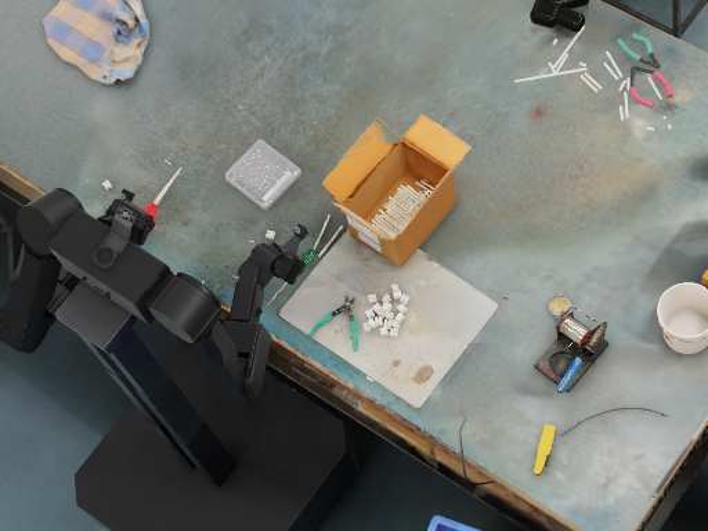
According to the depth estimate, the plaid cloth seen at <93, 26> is 467 cm from the camera.
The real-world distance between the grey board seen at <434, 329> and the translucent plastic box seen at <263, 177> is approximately 62 cm.
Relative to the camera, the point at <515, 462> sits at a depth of 397 cm.
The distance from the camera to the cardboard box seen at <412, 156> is 425 cm.
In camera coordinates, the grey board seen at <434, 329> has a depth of 415 cm.
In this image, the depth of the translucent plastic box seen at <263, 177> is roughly 439 cm.
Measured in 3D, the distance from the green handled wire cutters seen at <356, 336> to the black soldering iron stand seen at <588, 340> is 58 cm.
